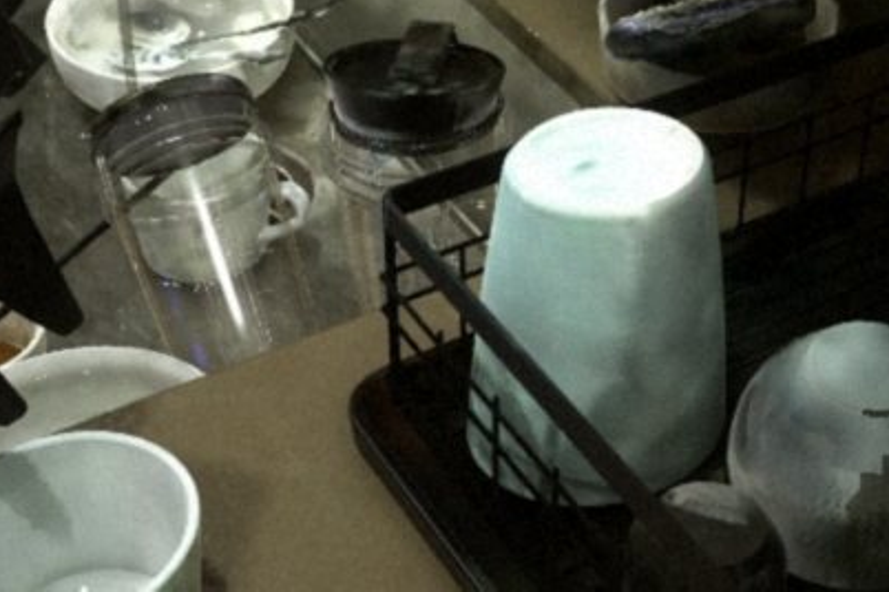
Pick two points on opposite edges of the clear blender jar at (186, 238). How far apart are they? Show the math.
True span ≈ 8.8 cm
Endpoints: (130, 260), (284, 201)
Span in the image = sqrt((284 - 130)^2 + (260 - 201)^2) = 165 px
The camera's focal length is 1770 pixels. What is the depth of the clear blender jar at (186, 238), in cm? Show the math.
Depth = focal length * true span / span in the image = 1770 * 8.8 / 165 = 94.4 cm
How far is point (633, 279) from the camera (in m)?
0.633
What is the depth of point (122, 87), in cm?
116.0
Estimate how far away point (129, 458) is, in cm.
63.2
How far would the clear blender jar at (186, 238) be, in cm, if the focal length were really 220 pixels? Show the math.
Depth = focal length * true span / span in the image = 220 * 8.8 / 165 = 11.7 cm
